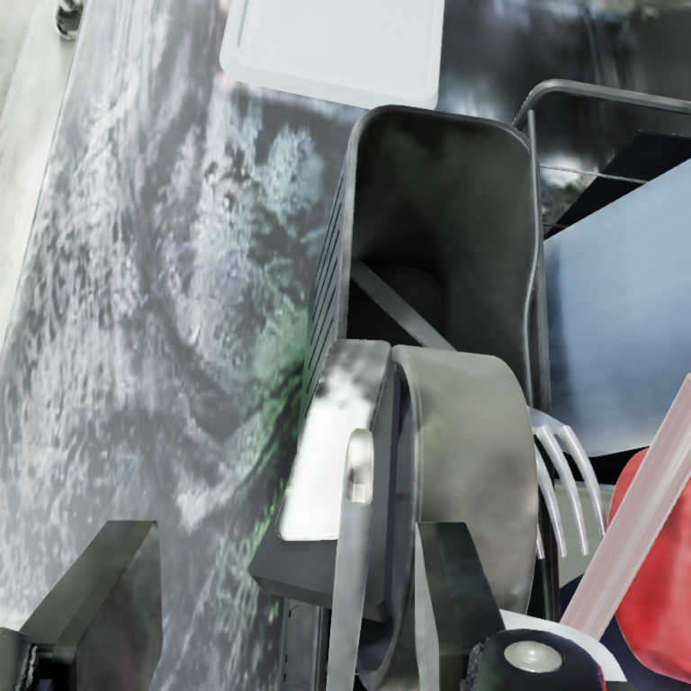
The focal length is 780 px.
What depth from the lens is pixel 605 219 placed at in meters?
0.258

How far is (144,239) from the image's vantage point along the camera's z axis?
389 millimetres

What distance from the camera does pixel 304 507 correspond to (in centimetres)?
15.7

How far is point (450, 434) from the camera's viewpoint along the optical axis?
0.148m

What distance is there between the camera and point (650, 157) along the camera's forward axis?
0.276 meters

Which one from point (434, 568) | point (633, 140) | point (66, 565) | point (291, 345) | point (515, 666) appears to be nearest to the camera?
point (515, 666)

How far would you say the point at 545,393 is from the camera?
21.9 centimetres

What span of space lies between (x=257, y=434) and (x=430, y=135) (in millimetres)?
167

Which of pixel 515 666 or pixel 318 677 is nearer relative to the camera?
pixel 515 666

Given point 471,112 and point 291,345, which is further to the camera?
point 471,112

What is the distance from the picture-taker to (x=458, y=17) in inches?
19.02

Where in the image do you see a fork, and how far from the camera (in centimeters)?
(549, 425), 20.3 centimeters

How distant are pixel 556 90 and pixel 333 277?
0.311ft

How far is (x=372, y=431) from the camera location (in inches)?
6.56

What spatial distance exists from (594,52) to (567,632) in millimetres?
479

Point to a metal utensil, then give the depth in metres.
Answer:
(346,551), 0.107 metres

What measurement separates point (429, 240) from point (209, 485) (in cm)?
14.6

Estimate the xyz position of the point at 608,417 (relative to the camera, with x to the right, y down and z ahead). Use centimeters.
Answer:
(8.9, 2.4, 26.2)

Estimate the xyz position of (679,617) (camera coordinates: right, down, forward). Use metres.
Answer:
(0.072, 0.058, 0.167)
